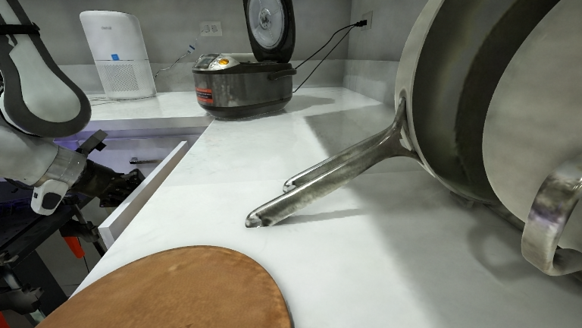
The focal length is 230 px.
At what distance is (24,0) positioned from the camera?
3.694 feet

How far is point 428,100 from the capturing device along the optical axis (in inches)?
12.10

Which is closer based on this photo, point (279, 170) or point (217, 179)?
point (217, 179)

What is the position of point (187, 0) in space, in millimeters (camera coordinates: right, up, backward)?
(-532, 840, -1190)

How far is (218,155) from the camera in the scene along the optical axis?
46.8 centimetres

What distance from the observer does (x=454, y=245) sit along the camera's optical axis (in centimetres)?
23.8

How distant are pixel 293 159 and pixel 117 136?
2.426 feet

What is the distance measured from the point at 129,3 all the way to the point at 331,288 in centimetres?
158.6

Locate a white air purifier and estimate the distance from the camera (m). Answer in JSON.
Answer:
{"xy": [125, 74], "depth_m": 1.057}

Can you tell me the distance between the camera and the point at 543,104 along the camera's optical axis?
6.06 inches

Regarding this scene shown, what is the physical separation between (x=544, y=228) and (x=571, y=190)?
0.025 metres

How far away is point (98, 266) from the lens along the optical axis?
222mm

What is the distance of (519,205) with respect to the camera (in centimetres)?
19.6

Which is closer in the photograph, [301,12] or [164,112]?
[164,112]

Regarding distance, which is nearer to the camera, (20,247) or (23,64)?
(23,64)

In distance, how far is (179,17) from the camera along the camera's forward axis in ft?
3.994

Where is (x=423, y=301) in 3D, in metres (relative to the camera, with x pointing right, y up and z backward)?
(0.107, -0.110, -0.185)

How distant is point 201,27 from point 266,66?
0.800 m
